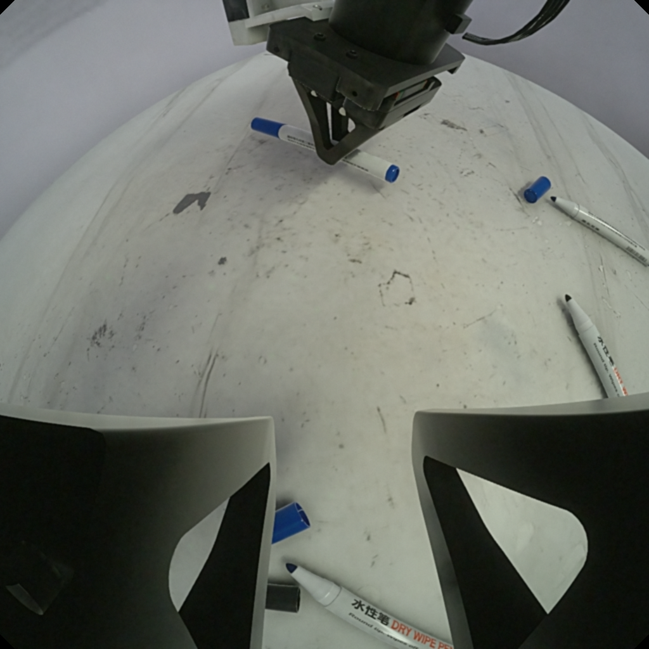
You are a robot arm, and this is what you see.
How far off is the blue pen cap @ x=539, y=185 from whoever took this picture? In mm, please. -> 190 mm
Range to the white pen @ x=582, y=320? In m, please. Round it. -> 0.14 m
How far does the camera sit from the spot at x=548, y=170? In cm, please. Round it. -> 22 cm
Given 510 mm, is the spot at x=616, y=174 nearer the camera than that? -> Yes
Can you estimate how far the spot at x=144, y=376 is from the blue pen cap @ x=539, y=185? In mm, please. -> 314 mm
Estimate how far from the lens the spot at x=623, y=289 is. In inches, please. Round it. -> 6 in
